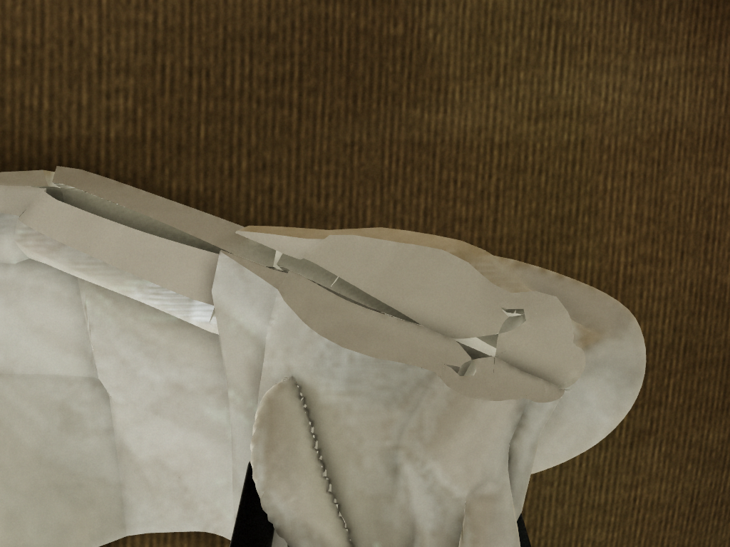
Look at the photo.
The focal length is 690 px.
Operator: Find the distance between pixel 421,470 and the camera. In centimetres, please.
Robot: 10.5 cm
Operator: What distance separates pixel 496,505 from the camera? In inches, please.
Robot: 4.0 in
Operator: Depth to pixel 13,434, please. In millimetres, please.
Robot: 223 mm
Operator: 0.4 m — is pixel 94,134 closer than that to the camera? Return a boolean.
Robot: true
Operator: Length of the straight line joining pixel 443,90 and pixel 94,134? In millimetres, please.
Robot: 125 mm
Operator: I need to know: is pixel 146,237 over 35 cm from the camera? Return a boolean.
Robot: false
